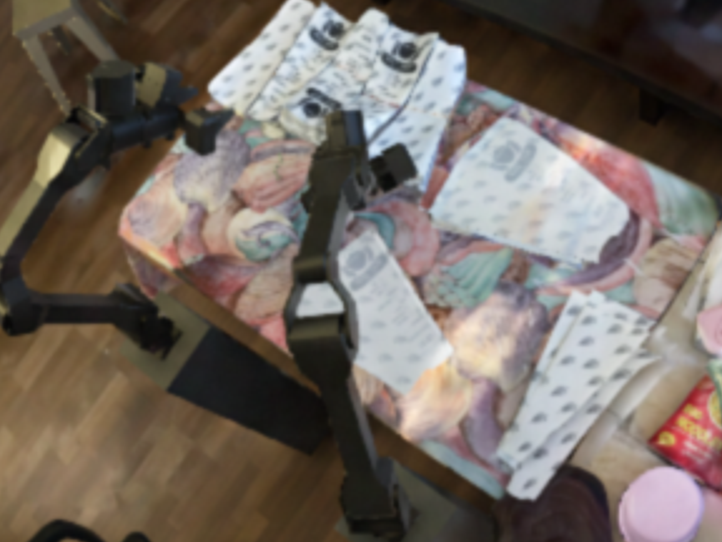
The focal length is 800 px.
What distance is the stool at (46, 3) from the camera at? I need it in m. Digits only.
2.4

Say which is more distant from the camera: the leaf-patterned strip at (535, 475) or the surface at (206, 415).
surface at (206, 415)

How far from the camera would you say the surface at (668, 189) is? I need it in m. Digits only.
1.2

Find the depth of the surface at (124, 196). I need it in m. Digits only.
2.5

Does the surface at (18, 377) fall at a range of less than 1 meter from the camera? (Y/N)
N

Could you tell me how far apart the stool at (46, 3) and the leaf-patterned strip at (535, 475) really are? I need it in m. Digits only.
2.2

